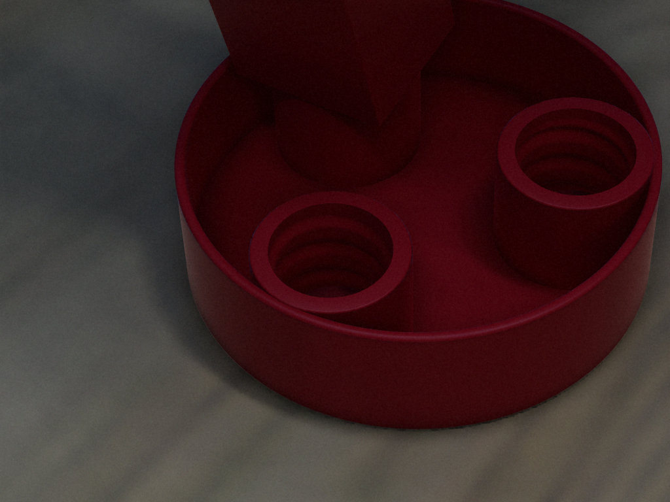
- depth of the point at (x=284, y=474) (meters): 0.397
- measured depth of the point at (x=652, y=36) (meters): 0.477
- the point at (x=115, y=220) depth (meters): 0.443
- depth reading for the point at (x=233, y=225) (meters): 0.435
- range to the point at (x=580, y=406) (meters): 0.405
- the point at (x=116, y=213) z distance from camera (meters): 0.445
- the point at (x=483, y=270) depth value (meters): 0.424
